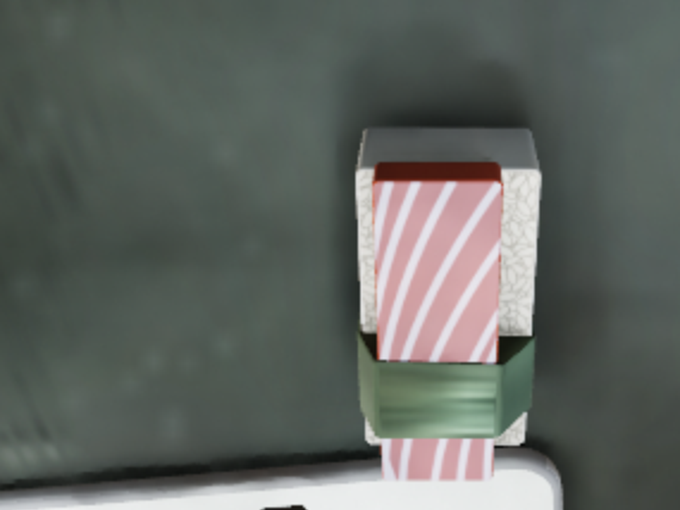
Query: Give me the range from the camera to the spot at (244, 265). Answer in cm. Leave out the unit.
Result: 23.0
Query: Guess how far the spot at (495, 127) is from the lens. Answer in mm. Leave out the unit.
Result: 207
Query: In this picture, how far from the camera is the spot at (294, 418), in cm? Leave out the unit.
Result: 25.2
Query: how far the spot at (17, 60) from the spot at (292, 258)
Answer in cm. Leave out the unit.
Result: 7.3
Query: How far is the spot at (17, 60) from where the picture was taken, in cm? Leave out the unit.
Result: 20.9
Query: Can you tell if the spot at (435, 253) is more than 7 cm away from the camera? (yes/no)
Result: yes
